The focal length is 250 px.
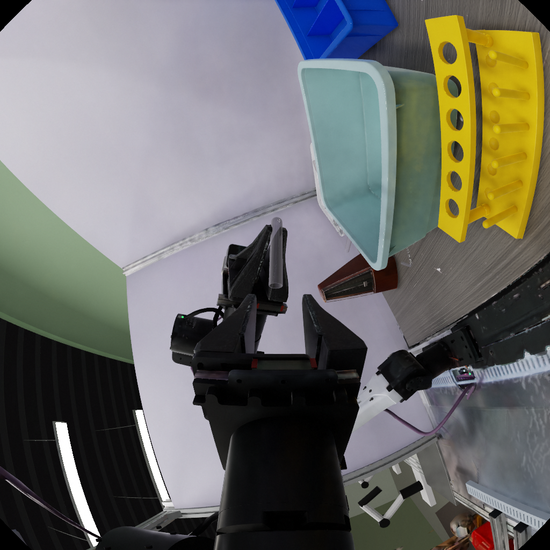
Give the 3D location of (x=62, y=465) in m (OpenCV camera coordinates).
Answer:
(-1.242, 1.113, 0.786)

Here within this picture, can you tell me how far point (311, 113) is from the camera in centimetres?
34.7

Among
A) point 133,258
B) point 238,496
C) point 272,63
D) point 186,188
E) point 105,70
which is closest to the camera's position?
point 238,496

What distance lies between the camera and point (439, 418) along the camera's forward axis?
534mm

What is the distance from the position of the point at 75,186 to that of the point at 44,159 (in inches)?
5.88

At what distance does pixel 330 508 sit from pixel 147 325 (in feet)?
3.33

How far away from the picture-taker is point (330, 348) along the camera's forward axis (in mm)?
124

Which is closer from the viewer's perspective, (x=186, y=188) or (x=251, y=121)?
(x=251, y=121)

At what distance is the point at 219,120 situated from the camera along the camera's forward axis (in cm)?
64.5

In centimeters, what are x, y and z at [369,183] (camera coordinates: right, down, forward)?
(19.2, -18.5, 46.5)

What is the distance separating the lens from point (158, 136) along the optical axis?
614 millimetres

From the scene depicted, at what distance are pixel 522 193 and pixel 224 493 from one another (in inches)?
13.76

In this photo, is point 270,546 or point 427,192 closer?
point 270,546

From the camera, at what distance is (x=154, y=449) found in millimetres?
697

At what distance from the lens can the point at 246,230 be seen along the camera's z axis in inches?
40.80

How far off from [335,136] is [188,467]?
1.02m

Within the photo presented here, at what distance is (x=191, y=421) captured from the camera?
735 mm

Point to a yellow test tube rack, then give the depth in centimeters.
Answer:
(504,112), 14.2 centimeters

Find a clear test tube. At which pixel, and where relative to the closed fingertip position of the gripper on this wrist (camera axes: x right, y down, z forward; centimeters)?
[277, 277], offset (-0.2, -2.5, 1.5)
